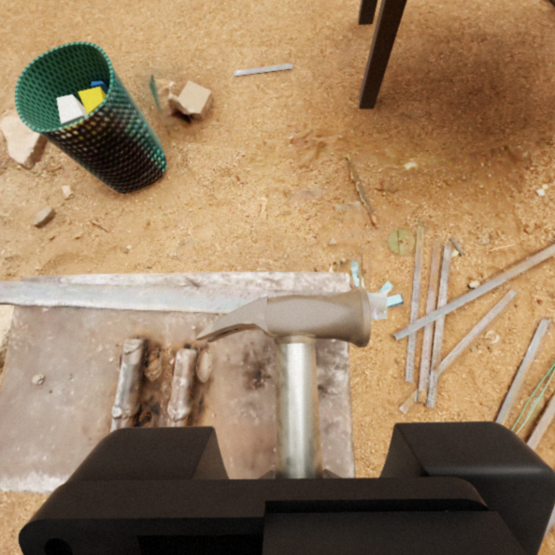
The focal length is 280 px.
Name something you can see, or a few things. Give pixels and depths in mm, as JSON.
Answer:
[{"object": "green mesh basket", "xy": [113, 152], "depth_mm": 629}, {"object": "grey metal strip", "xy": [141, 301], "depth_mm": 208}]

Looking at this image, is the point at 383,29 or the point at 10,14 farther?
the point at 10,14

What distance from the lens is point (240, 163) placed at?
0.758 m

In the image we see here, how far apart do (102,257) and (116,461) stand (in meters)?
0.795

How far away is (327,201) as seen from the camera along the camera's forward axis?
713 millimetres

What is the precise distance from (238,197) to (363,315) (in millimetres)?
656

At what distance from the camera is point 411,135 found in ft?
2.436

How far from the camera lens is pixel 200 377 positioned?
0.614 ft

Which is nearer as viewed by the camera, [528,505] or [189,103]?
[528,505]

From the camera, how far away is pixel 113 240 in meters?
0.725

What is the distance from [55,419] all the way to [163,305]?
0.362ft

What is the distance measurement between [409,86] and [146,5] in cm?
85.8

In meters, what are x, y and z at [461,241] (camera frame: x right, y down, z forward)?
(0.438, -0.081, 0.657)

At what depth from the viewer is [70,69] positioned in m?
0.636

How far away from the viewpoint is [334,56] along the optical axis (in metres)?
0.826

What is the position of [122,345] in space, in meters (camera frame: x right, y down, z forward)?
(-0.115, 0.052, 0.206)

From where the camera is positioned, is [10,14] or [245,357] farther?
[10,14]

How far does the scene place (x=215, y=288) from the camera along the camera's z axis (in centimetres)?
20.5
